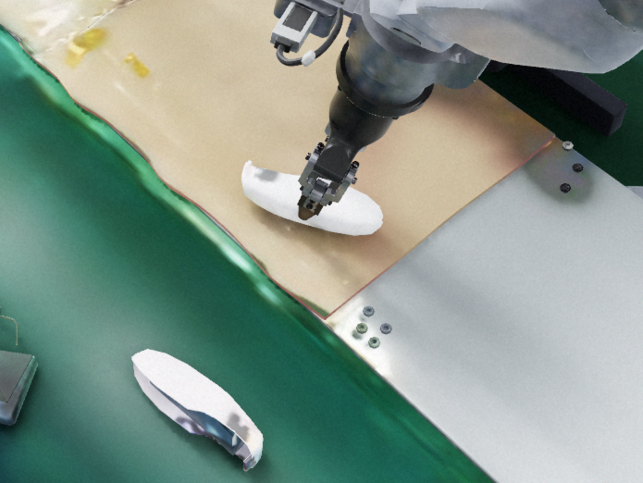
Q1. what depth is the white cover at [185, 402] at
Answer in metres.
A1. 0.823 m.

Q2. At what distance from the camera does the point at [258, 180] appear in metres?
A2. 0.925 m.

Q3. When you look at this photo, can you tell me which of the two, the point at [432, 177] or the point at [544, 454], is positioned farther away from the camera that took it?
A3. The point at [432, 177].

